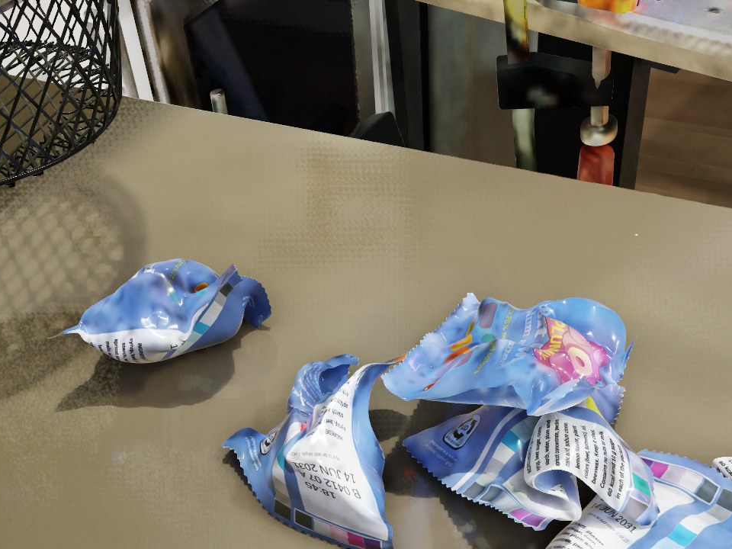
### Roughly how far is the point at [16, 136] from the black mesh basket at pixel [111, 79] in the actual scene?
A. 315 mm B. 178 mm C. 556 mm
B. 178 mm

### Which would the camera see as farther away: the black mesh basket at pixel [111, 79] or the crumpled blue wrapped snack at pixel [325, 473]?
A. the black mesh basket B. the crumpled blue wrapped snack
A. the black mesh basket

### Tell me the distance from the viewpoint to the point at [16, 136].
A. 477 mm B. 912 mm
A. 477 mm

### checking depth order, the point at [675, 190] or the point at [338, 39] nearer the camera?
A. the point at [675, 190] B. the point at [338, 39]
B. the point at [338, 39]

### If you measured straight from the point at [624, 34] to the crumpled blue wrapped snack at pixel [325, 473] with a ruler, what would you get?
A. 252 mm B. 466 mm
B. 466 mm

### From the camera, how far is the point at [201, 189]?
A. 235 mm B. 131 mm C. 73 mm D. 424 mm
D. 424 mm

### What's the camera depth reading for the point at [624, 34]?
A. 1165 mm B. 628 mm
B. 628 mm

